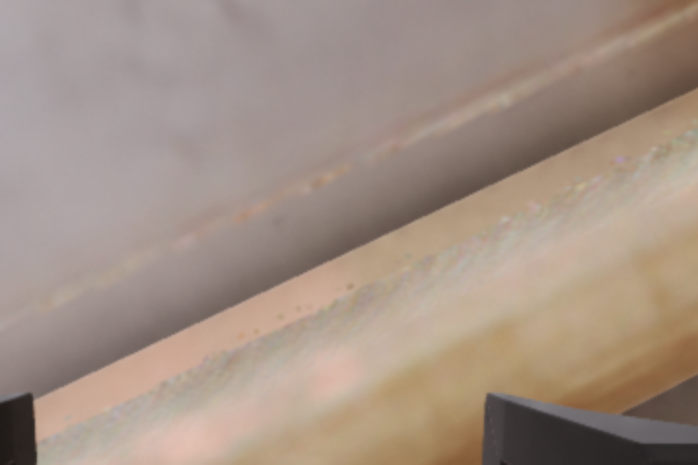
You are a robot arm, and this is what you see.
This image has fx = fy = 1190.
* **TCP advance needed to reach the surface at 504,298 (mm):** 92
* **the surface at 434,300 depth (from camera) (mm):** 297
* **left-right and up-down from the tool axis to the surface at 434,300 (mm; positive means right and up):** 43, -13
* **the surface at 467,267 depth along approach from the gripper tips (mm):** 99
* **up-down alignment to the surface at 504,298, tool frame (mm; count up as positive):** -12
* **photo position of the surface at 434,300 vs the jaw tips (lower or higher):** higher
